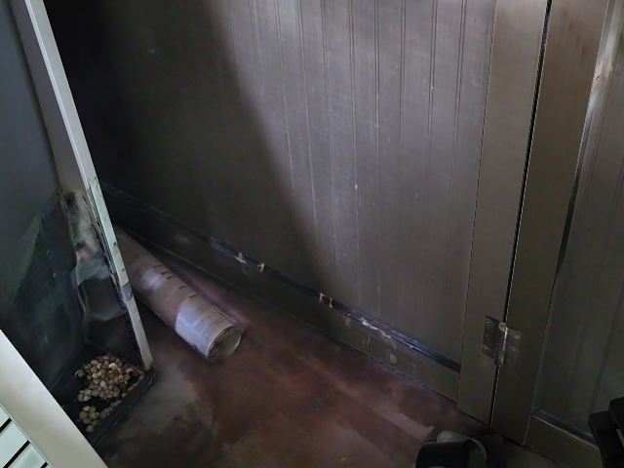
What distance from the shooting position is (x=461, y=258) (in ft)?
4.31

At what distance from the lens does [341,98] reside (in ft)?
4.06

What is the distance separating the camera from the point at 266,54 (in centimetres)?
126.1

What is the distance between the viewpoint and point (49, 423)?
108.1 cm

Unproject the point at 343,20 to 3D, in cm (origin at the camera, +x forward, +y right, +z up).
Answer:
(114.9, 3.2, 21.6)

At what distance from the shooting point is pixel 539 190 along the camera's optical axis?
1.12m

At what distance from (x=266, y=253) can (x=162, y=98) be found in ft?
0.88

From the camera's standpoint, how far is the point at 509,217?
1.18 meters

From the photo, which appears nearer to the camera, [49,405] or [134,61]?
[49,405]

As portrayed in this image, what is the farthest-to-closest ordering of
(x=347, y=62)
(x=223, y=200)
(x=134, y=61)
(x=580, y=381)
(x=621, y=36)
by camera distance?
1. (x=223, y=200)
2. (x=134, y=61)
3. (x=580, y=381)
4. (x=347, y=62)
5. (x=621, y=36)

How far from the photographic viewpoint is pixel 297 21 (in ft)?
3.91

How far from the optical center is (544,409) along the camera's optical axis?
1.43 metres

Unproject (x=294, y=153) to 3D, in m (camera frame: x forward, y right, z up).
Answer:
(1.364, -0.021, 0.097)

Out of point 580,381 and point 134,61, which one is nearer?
point 580,381

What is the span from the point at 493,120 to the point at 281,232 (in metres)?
0.49

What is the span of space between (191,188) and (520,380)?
0.52m

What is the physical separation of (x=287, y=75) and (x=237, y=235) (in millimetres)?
375
